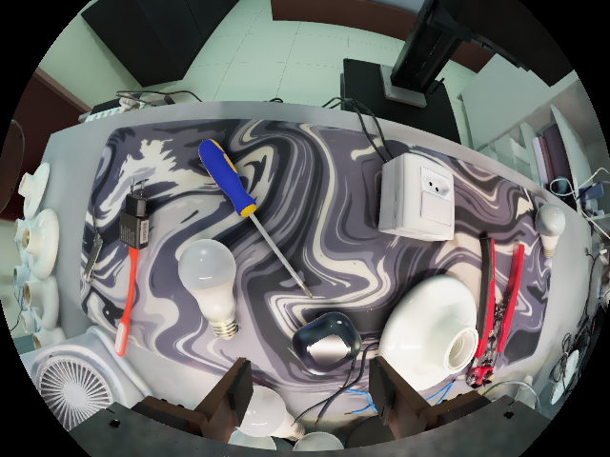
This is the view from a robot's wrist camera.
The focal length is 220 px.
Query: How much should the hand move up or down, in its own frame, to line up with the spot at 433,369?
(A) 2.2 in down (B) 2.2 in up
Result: (A) 2.2 in down
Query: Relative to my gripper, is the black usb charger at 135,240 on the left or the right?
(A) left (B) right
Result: (A) left
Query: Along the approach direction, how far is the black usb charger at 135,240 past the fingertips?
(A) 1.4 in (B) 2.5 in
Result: (B) 2.5 in
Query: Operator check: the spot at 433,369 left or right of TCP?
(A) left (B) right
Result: (B) right
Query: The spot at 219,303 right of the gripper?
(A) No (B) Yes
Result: (A) No
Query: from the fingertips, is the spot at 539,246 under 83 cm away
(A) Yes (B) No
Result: (A) Yes
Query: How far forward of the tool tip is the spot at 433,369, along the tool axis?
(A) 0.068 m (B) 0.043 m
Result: (A) 0.068 m
